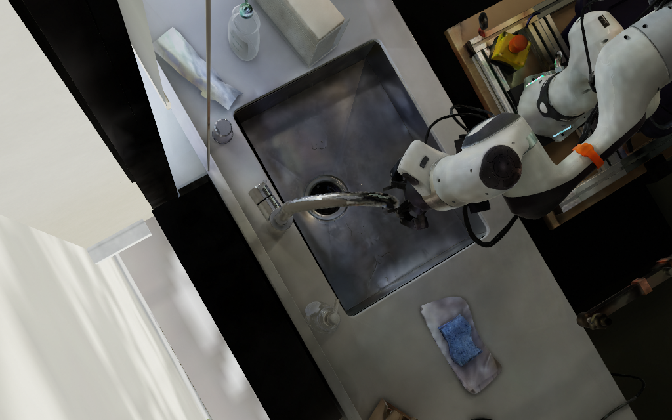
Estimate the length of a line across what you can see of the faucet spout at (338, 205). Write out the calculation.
Actual span: about 24.2 cm
Edge pixels: (278, 212), (398, 200)
Span in pixels = sqrt((398 - 278)^2 + (212 - 200)^2) = 121 px
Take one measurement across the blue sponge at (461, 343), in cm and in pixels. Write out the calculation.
Actual span: about 10.3 cm
Edge pixels: (450, 320), (469, 360)
Span in pixels = sqrt((469 - 450)^2 + (360 - 320)^2) = 44 px
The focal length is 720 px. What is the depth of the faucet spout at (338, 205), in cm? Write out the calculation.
Distance = focal length * actual span / span in pixels = 720 * 24.2 / 121 = 144.0 cm
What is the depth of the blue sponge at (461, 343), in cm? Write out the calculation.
Distance = focal length * actual span / span in pixels = 720 * 10.3 / 44 = 168.5 cm
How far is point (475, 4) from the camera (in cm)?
278.7
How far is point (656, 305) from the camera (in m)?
2.770
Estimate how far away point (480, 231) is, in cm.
185.5
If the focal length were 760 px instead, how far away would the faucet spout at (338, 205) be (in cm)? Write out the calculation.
Distance = focal length * actual span / span in pixels = 760 * 24.2 / 121 = 152.0 cm
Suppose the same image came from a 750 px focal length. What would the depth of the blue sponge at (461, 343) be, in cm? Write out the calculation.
Distance = focal length * actual span / span in pixels = 750 * 10.3 / 44 = 175.6 cm
